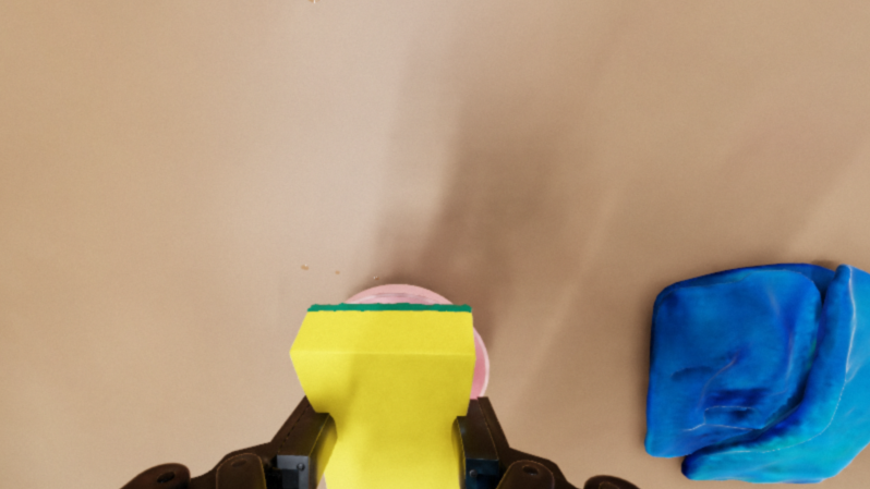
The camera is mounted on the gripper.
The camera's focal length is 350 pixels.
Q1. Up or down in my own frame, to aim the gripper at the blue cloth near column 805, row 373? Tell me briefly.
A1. You'd move down.

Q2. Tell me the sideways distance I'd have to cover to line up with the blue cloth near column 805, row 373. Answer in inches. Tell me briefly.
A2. 11.9 in right, approximately.

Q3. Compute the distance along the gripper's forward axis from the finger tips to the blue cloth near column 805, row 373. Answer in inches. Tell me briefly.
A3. About 4.8 in along the axis.

